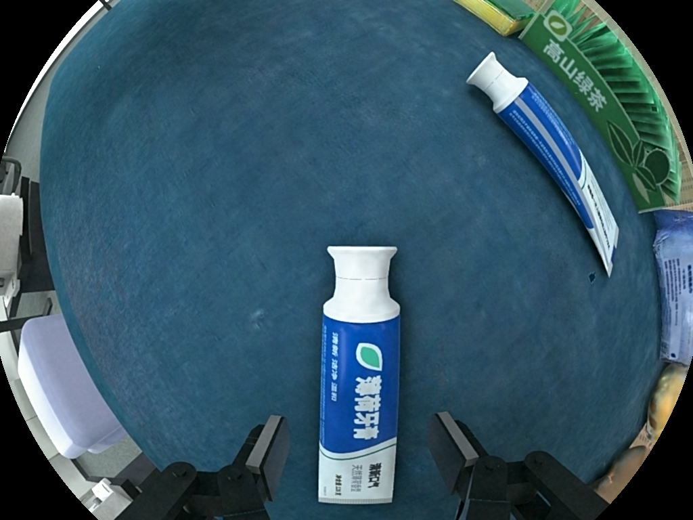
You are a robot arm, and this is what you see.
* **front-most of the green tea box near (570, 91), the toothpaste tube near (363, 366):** toothpaste tube
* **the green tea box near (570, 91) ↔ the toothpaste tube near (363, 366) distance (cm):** 32
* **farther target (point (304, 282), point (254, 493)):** point (304, 282)
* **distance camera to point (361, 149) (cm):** 14
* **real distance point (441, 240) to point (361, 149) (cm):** 7
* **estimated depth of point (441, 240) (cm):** 14
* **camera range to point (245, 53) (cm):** 14
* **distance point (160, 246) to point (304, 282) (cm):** 11
